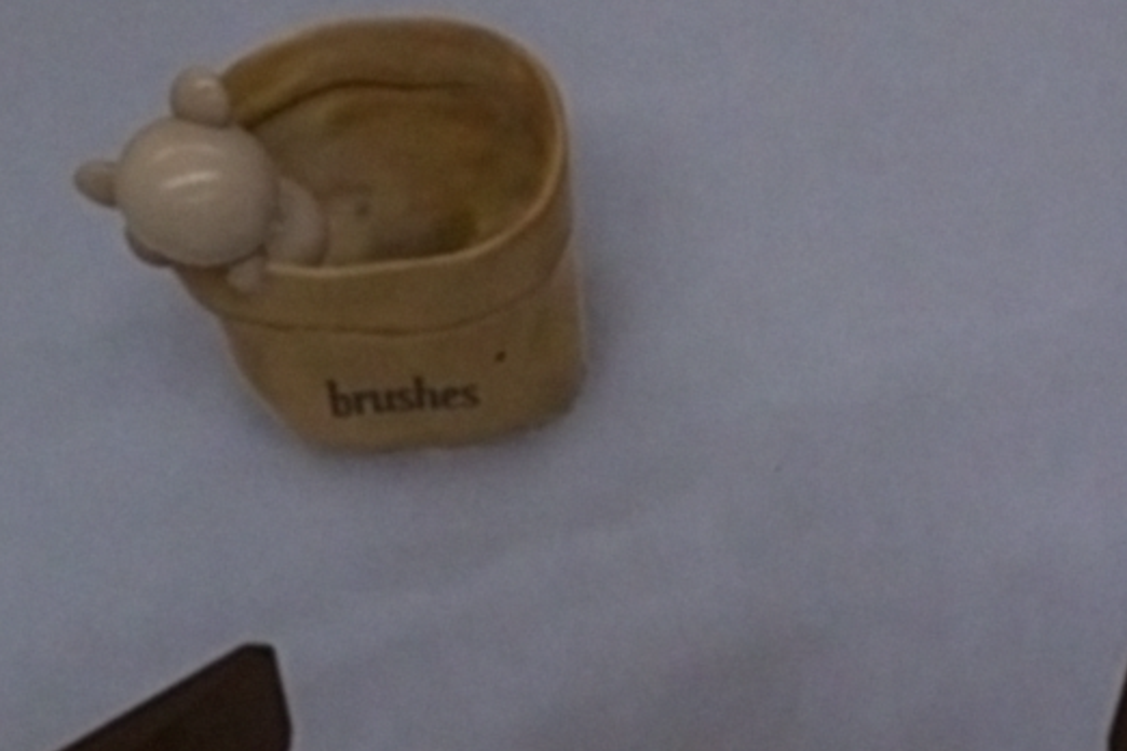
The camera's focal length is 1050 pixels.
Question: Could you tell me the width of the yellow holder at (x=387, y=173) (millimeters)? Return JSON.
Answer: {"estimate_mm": 80}

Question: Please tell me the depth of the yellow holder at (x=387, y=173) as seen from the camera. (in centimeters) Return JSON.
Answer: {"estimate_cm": 26.1}

